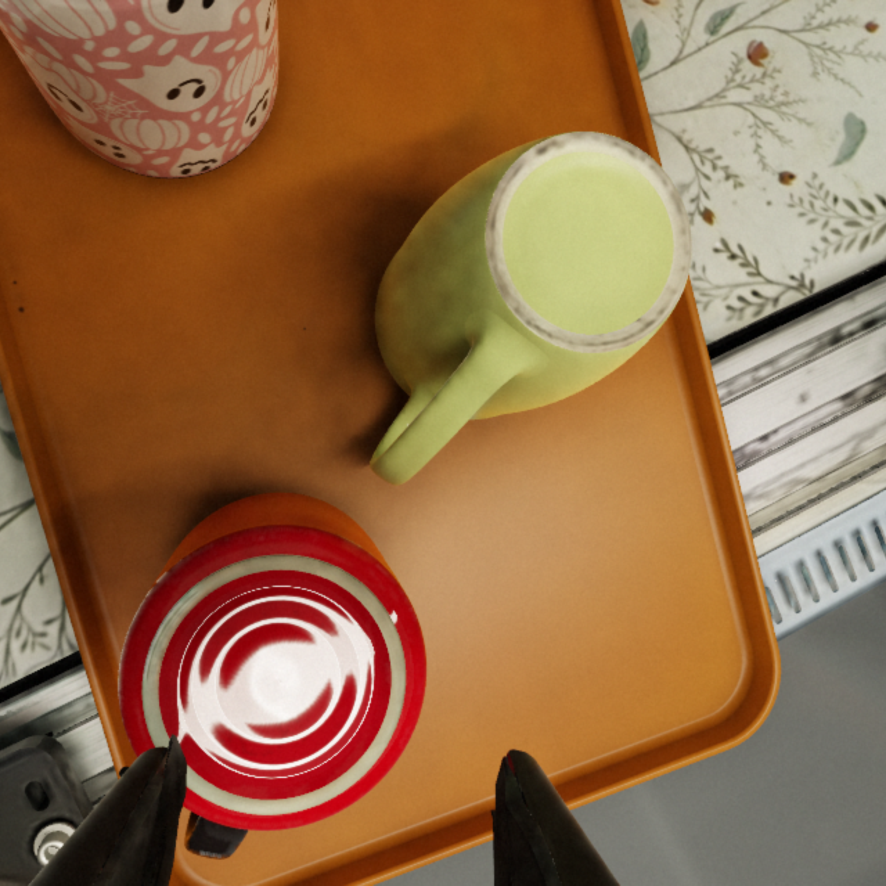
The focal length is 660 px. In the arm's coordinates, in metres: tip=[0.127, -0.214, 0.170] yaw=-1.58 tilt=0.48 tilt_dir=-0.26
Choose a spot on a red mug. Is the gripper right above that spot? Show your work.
Red mug: at (213, 649)
Where the gripper would land: (305, 624)
Offset right in the picture ≈ -0.024 m
Offset up in the picture ≈ -0.007 m
Picture right, in the arm's axes = (cos(yaw), sin(yaw)) = (cos(-1.58), sin(-1.58)) = (-0.009, -1.000)
Picture up, in the arm's axes = (-sin(yaw), cos(yaw)) = (1.000, -0.009)
Move = offset right * picture right + offset up * picture up = -0.024 * (-0.009, -1.000) + (-0.007) * (1.000, -0.009) = (-0.007, 0.024) m
Target = tip + move = (0.127, -0.214) + (-0.007, 0.024) = (0.120, -0.190) m
Distance to move = sqrt((-0.007)^2 + 0.024^2) = 0.025 m
Lined up (within 0.02 m)? 0.025 >= 0.02, so no
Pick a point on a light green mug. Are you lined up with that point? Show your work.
Light green mug: at (533, 234)
Where the gripper would land: (305, 624)
Offset right in the picture ≈ 0.054 m
Offset up in the picture ≈ 0.105 m
Picture right, in the arm's axes = (cos(yaw), sin(yaw)) = (cos(-1.58), sin(-1.58)) = (-0.009, -1.000)
Picture up, in the arm's axes = (-sin(yaw), cos(yaw)) = (1.000, -0.009)
Move = offset right * picture right + offset up * picture up = 0.054 * (-0.009, -1.000) + 0.105 * (1.000, -0.009) = (0.105, -0.055) m
Target = tip + move = (0.127, -0.214) + (0.105, -0.055) = (0.232, -0.269) m
Distance to move = sqrt(0.105^2 + (-0.055)^2) = 0.119 m
Lined up (within 0.02 m)? 0.119 >= 0.02, so no
